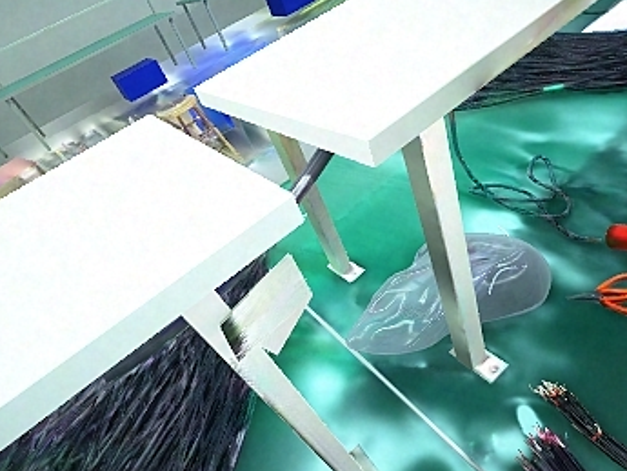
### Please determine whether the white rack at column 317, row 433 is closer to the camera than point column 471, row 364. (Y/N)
Y

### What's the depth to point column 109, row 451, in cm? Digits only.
51.3

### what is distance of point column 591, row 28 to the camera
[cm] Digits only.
112.9

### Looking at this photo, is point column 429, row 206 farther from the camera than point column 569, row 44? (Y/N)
N

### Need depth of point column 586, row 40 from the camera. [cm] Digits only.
100.8

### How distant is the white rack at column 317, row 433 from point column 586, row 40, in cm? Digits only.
115.3

